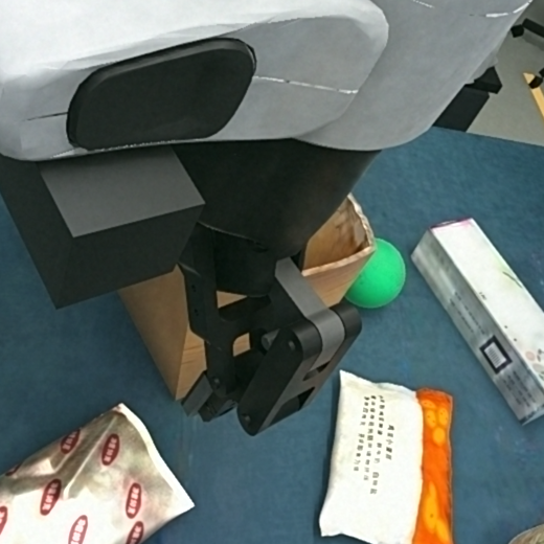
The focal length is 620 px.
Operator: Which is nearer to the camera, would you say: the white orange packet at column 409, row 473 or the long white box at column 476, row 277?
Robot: The white orange packet is in front.
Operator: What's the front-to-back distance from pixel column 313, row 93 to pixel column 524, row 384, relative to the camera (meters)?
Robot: Pixel column 524, row 384 sits 0.412 m further back.
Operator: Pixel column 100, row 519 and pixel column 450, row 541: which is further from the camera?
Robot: The farther one is pixel column 450, row 541.
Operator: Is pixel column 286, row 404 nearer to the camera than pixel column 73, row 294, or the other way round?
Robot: Pixel column 73, row 294 sits closer.
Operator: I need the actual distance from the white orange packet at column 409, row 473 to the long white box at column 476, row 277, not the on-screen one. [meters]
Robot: Just about 0.200 m.
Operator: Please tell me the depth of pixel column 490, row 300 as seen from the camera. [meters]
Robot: The depth is 0.555 m.
